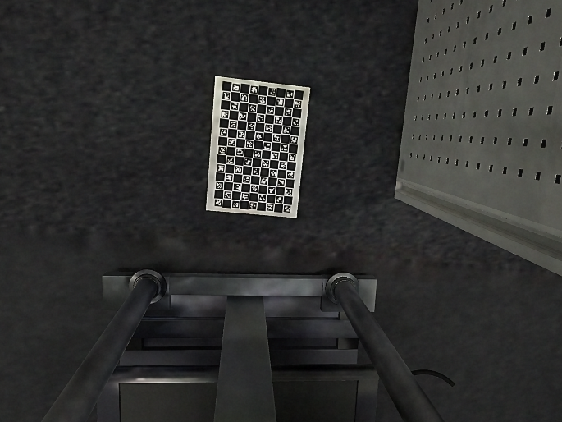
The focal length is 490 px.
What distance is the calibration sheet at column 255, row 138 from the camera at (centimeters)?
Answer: 111
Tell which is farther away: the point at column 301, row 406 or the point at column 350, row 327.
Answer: point at column 350, row 327
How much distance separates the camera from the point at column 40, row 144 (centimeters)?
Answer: 108
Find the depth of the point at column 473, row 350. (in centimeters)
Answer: 124
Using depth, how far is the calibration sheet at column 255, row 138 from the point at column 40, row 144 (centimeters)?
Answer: 46
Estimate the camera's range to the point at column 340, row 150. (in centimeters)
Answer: 113
